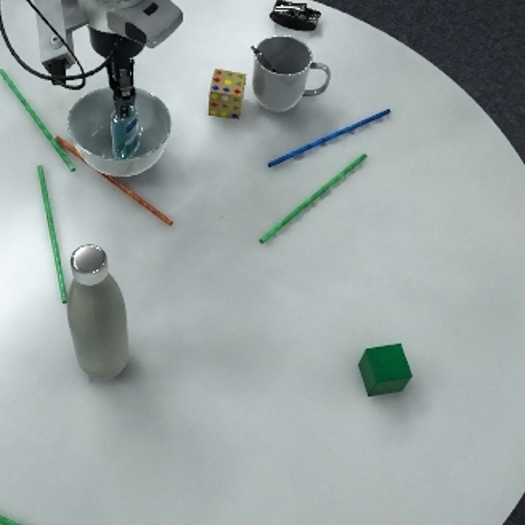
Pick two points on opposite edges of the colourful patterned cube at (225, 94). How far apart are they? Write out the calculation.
Actual size ≈ 7.5 cm
Endpoints: (222, 116), (230, 70)
Size in pixels = √((230 − 222)² + (116 − 70)²) = 47 px
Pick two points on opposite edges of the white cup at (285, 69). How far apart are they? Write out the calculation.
Actual size ≈ 11.1 cm
Endpoints: (270, 37), (300, 99)
Size in pixels = √((300 − 270)² + (99 − 37)²) = 69 px
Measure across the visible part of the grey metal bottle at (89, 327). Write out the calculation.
Actual size ≈ 6.5 cm
Endpoints: (70, 331), (126, 321)
Size in pixels = √((126 − 70)² + (331 − 321)²) = 57 px
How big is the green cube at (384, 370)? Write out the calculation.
Actual size ≈ 6.4 cm
Endpoints: (379, 346), (390, 393)
Size in pixels = √((390 − 379)² + (393 − 346)²) = 48 px
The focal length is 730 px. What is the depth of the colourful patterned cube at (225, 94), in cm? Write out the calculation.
Depth = focal length × actual size / size in pixels = 730 × 7.5 / 47 = 116.5 cm
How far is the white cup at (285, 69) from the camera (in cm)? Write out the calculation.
Depth = focal length × actual size / size in pixels = 730 × 11.1 / 69 = 117.4 cm
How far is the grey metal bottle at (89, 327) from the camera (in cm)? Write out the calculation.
Depth = focal length × actual size / size in pixels = 730 × 6.5 / 57 = 83.2 cm
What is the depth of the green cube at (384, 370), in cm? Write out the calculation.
Depth = focal length × actual size / size in pixels = 730 × 6.4 / 48 = 97.3 cm
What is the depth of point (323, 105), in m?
1.257
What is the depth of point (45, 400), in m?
0.949
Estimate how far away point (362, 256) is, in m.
1.098
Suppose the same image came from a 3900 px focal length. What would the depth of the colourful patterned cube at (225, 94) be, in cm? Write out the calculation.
Depth = focal length × actual size / size in pixels = 3900 × 7.5 / 47 = 622.3 cm
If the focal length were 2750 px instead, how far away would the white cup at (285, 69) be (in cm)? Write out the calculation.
Depth = focal length × actual size / size in pixels = 2750 × 11.1 / 69 = 442.4 cm
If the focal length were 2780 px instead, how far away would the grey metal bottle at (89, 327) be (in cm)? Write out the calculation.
Depth = focal length × actual size / size in pixels = 2780 × 6.5 / 57 = 317.0 cm
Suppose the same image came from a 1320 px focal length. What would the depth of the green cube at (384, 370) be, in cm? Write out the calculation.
Depth = focal length × actual size / size in pixels = 1320 × 6.4 / 48 = 176.0 cm
